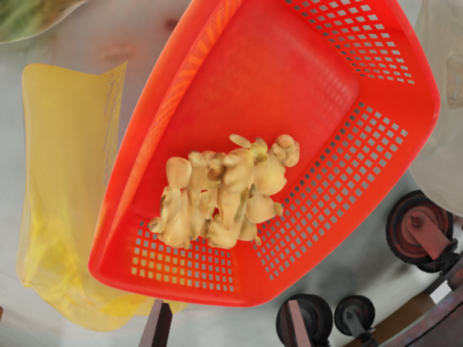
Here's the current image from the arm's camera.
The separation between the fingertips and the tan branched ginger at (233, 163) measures 13 centimeters.
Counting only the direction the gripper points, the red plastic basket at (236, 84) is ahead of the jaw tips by 16 centimeters.
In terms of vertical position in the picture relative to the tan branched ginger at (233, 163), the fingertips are further down.
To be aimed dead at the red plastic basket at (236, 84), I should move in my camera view up.
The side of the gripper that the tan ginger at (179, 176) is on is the left.
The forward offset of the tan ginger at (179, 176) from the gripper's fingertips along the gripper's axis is 12 centimeters.
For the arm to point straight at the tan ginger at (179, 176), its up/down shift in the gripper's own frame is 2 centimeters up.
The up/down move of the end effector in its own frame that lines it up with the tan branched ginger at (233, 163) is 3 centimeters up.
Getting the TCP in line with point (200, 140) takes 3 centimeters left and 4 centimeters up.
